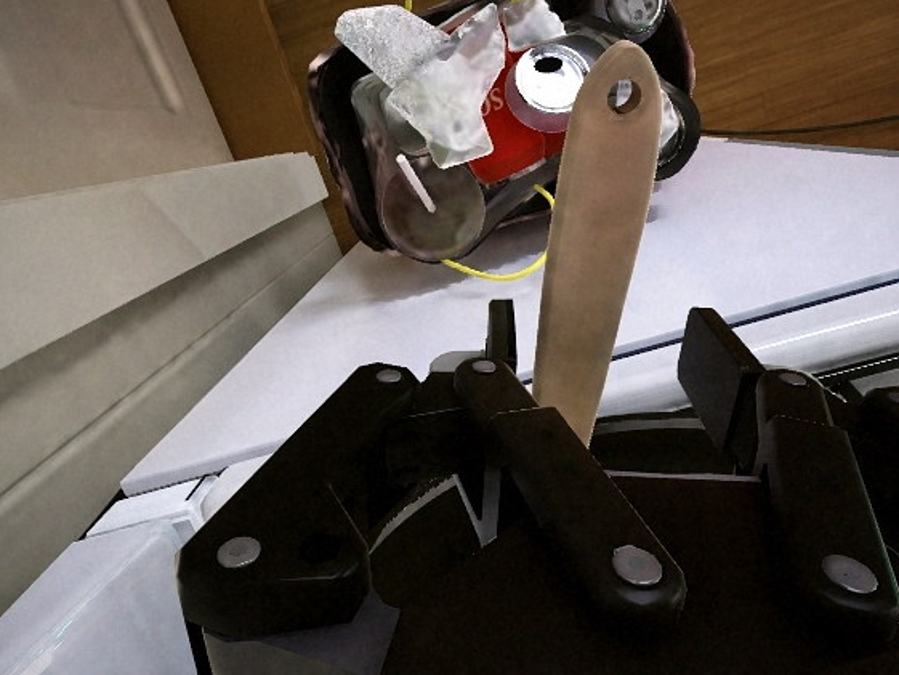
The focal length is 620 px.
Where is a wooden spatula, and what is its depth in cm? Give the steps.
Location: (590, 254)
Edge pixels: (550, 233), (638, 250)
Size in pixels = √((638 − 550)² + (250 − 233)²) = 90 px
Actual size ≈ 2.4 cm
Distance = focal length × actual size / size in pixels = 620 × 2.4 / 90 = 16.5 cm
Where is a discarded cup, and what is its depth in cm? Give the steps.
Location: (431, 231)
Edge pixels: (383, 195), (481, 224)
Size in pixels = √((481 − 383)² + (224 − 195)²) = 102 px
Actual size ≈ 8.2 cm
Distance = focal length × actual size / size in pixels = 620 × 8.2 / 102 = 49.8 cm
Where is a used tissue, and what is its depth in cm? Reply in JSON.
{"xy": [459, 85], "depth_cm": 41.6}
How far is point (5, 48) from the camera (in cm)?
62.5
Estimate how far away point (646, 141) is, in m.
0.14
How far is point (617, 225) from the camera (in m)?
0.15
